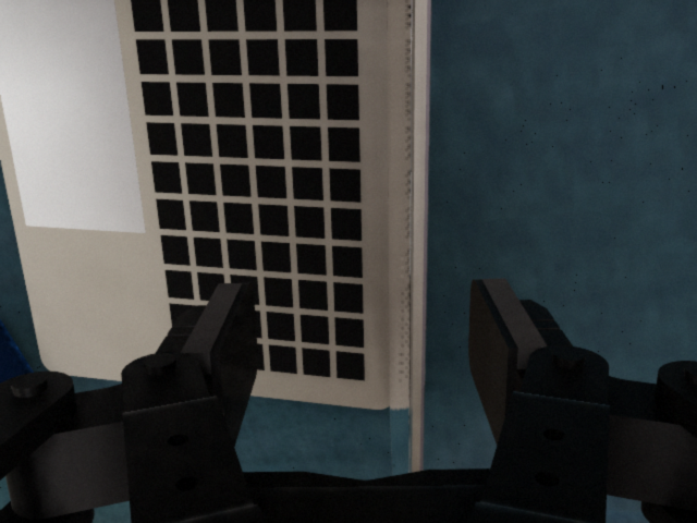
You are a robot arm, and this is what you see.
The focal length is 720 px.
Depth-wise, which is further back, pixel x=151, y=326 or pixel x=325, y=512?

pixel x=151, y=326

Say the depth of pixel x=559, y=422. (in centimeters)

8.7

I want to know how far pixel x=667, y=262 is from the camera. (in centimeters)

33.1

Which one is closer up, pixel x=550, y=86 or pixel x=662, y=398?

pixel x=662, y=398

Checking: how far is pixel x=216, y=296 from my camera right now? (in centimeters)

14.6

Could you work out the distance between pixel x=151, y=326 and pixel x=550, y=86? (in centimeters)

24.0

